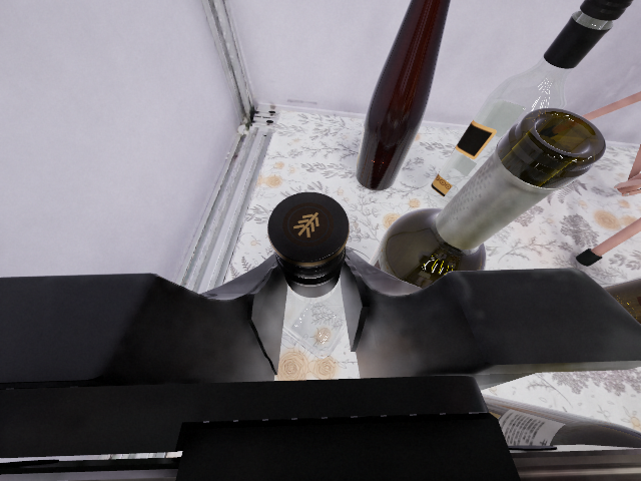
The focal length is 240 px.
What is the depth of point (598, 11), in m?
0.18
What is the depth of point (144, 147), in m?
0.31
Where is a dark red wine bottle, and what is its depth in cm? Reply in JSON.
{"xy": [412, 45], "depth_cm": 24.1}
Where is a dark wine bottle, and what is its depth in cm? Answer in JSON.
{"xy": [540, 165], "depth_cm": 8.4}
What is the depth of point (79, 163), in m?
0.24
